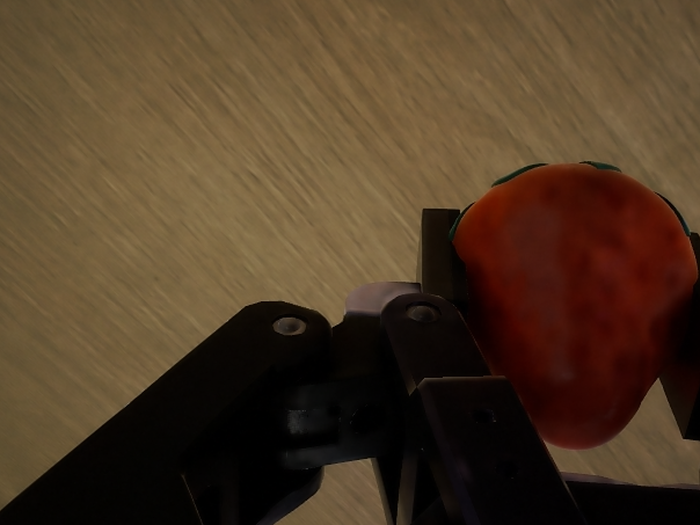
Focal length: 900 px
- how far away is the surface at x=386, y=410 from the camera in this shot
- 5.0 inches
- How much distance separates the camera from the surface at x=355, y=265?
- 12.1 inches
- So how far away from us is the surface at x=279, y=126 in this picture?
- 11.3 inches
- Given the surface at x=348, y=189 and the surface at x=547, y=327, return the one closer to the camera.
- The surface at x=547, y=327
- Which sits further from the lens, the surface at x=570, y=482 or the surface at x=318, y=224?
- The surface at x=318, y=224
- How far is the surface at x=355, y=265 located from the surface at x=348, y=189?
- 1.1 inches
